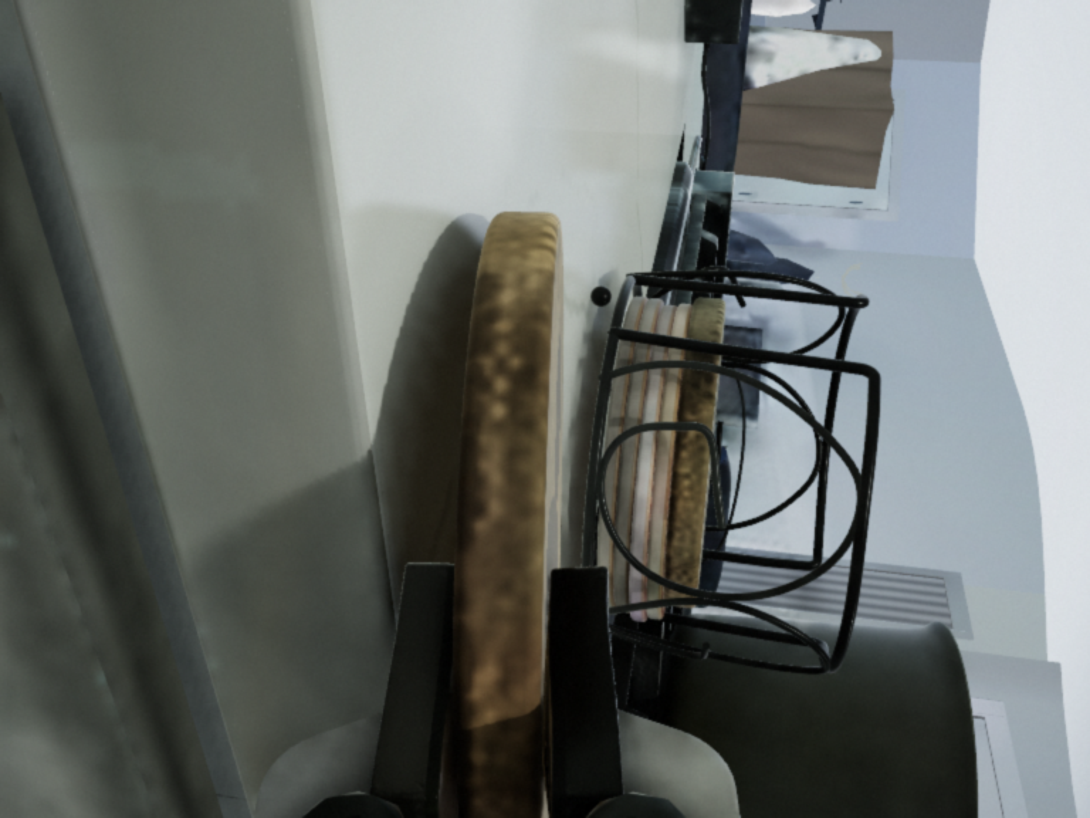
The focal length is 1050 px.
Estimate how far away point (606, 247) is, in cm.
33.9
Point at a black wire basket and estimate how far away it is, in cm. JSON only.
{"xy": [870, 452], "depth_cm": 27.0}
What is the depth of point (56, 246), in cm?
16.5
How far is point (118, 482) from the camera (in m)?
0.185
